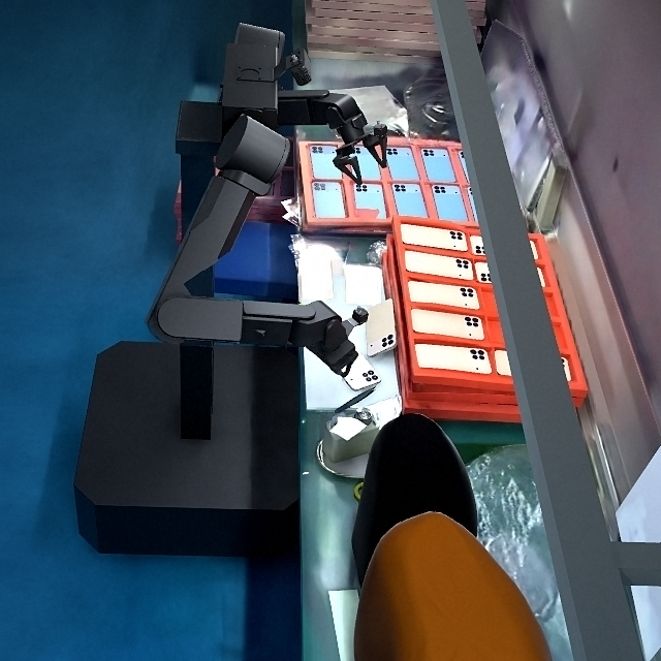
The actual distance between the white phone at (444,235) and the red tray at (355,219) is close to 0.27 meters.
Measured from the camera, the white phone at (444,235) is 2.70 meters away.
For the spot at pixel (22,392) versus the red tray at (355,219), closer to the camera is the red tray at (355,219).
